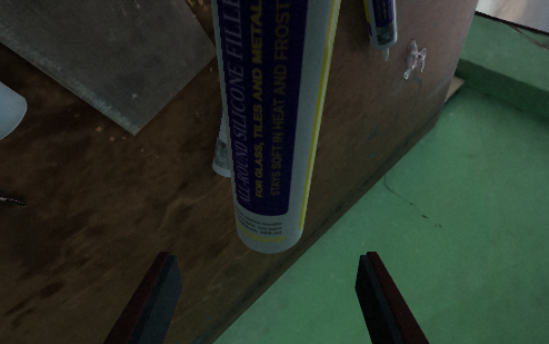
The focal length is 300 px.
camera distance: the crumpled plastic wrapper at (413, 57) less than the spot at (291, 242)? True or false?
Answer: False
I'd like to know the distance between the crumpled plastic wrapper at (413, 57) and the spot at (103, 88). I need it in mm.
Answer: 639 millimeters
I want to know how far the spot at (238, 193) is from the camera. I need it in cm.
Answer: 16.8 centimeters
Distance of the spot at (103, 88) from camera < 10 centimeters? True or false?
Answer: False
